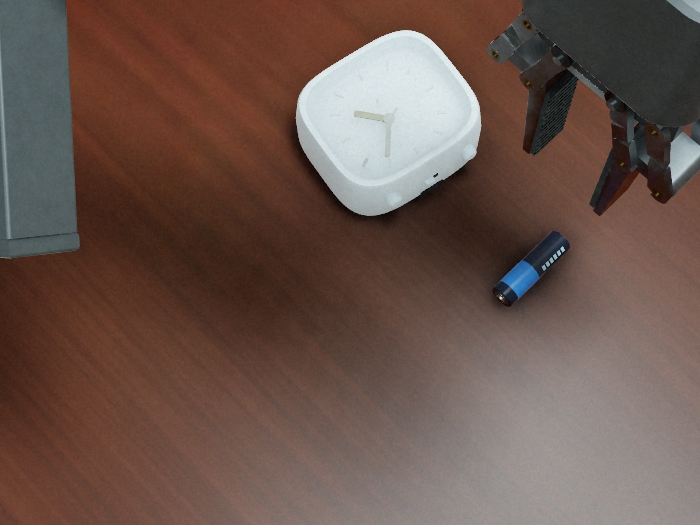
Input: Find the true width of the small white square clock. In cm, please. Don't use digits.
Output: ten centimetres
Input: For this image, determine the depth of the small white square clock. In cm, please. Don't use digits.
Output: seventy-three centimetres
